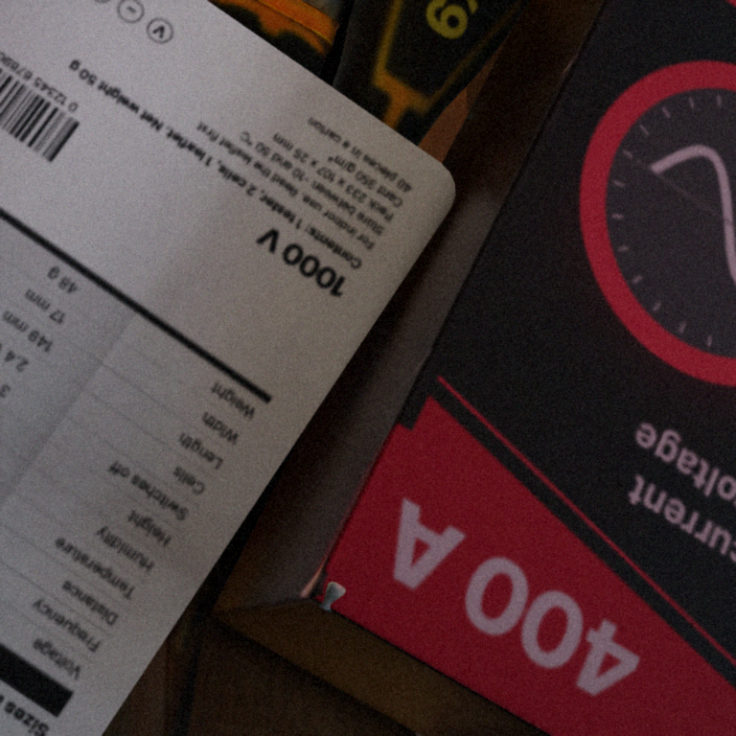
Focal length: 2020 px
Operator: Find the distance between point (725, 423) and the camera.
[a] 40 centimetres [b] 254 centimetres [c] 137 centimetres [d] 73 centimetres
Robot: a
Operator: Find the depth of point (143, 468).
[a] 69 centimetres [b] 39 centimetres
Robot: b
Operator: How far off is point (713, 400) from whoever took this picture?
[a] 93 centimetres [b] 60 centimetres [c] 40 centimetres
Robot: c
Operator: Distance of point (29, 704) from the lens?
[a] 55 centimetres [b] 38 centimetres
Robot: b
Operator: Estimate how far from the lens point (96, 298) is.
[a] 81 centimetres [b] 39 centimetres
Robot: b
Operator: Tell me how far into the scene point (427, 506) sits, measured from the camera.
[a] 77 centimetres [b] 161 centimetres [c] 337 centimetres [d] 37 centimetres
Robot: d
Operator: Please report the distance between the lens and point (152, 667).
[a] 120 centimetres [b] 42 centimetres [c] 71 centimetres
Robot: b
